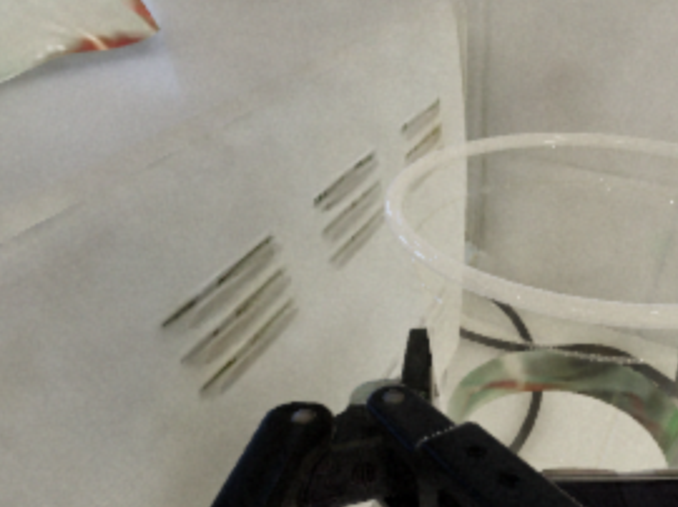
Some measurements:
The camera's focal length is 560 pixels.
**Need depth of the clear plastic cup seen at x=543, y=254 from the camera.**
15.7 cm, roughly.

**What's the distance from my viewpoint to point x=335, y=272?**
Roughly 16.7 cm from the viewpoint.

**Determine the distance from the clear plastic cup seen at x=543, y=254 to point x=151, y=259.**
About 10.4 cm.

